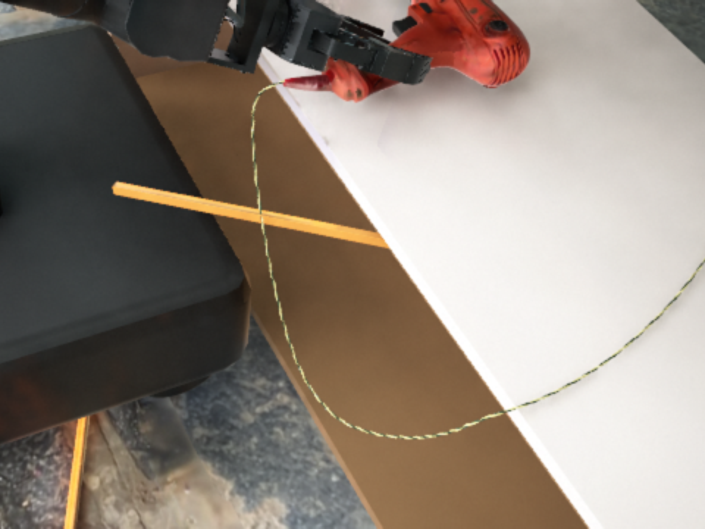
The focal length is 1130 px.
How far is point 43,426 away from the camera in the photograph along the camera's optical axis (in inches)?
53.87

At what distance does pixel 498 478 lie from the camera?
1.431 meters

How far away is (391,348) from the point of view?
1547mm

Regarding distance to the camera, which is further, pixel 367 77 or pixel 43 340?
pixel 43 340

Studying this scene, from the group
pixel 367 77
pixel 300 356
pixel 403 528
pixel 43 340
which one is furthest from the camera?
pixel 300 356

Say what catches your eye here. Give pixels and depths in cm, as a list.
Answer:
- long thin yellow strip (71,516): 139.6 cm

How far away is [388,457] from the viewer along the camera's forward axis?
4.698 ft

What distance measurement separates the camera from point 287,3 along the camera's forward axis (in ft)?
3.376

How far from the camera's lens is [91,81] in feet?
5.173

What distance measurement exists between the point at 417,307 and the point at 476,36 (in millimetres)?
552

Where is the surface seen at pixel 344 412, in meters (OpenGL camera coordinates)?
(-0.011, -0.191, -1.470)

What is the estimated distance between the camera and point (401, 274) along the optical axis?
1640 millimetres

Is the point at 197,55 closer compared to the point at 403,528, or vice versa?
the point at 197,55

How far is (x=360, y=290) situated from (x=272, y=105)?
0.409 meters

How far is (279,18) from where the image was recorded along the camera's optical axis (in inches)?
40.20

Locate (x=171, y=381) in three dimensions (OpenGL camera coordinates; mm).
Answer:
(-229, -148, -1427)

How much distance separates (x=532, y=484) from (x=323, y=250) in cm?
45.6

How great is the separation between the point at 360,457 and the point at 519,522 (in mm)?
209
